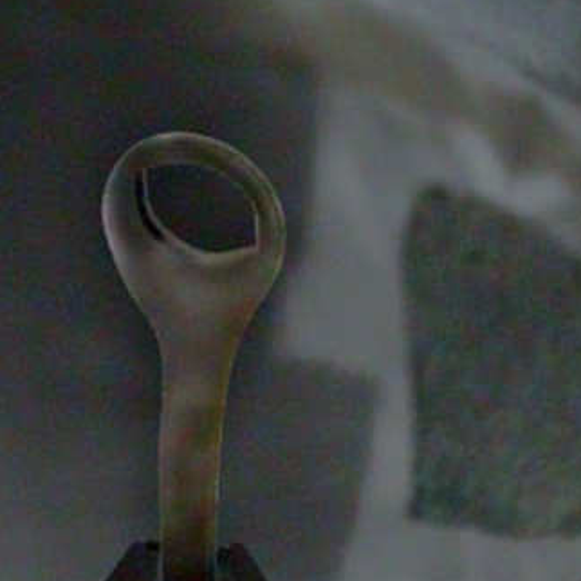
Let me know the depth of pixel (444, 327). 12.0cm
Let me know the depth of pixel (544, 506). 13.7cm
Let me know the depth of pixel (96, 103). 9.8cm
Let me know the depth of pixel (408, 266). 11.5cm
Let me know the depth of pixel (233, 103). 10.3cm
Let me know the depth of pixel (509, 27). 10.7cm
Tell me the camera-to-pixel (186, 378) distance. 7.3cm
